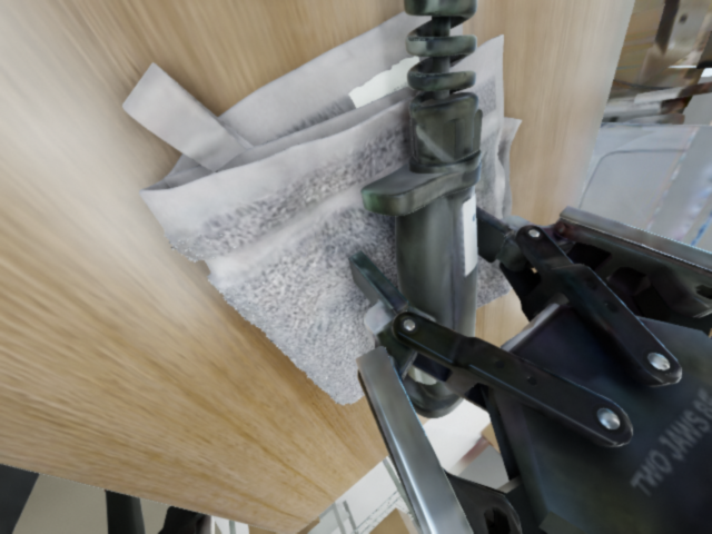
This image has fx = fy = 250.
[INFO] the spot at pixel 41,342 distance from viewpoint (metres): 0.097
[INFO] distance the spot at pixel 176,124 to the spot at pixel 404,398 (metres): 0.106
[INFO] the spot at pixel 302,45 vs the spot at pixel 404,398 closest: spot at pixel 404,398
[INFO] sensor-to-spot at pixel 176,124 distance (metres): 0.074
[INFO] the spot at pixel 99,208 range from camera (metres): 0.089
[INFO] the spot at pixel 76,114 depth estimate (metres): 0.077
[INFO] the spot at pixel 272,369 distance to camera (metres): 0.161
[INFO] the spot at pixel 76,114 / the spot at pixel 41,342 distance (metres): 0.087
